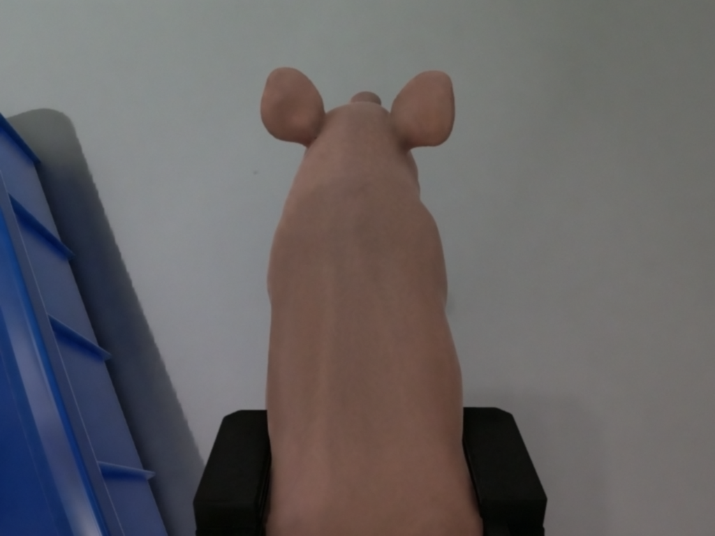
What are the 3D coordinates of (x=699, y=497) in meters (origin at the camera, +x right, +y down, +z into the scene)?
(0.119, 0.080, 0.194)

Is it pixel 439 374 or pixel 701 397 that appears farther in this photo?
pixel 701 397

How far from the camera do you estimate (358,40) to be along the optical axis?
0.273 meters

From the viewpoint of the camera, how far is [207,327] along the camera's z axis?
217 millimetres

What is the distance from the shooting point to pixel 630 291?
8.80 inches

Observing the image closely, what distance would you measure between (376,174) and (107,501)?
0.104 m

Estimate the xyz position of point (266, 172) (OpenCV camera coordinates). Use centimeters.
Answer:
(-4.0, -4.2, 24.4)

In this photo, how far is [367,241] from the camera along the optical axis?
7.8 centimetres

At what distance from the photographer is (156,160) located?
246 millimetres

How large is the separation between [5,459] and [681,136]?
302 millimetres

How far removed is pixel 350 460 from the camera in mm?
68

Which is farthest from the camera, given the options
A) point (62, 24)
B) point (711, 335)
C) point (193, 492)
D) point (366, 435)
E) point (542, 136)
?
point (62, 24)

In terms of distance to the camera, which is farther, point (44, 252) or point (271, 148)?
point (271, 148)

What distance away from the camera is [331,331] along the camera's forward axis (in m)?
0.075

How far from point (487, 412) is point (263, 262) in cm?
15.8

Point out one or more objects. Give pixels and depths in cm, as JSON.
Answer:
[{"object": "pink pig figurine", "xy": [364, 447], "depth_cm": 6.8}]

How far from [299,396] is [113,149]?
21.3 centimetres

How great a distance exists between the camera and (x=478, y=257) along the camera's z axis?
22.9 cm
